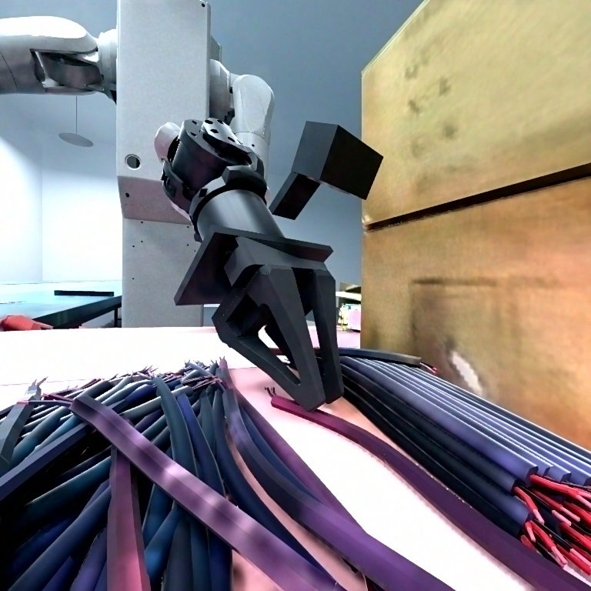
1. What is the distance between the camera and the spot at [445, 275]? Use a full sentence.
The spot at [445, 275] sits 0.173 m from the camera.
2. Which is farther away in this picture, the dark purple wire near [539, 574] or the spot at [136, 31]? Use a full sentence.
Measured from the camera, the farther of the dark purple wire near [539, 574] and the spot at [136, 31] is the spot at [136, 31].
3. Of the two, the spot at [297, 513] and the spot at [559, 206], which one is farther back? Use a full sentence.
Between the spot at [297, 513] and the spot at [559, 206], the object deeper in the scene is the spot at [559, 206].
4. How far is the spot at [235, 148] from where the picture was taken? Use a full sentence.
The spot at [235, 148] appears at a camera distance of 0.221 m.
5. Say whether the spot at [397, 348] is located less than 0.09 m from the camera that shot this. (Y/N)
N
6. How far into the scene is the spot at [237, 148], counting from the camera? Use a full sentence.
The distance from the camera to the spot at [237, 148] is 0.221 m.
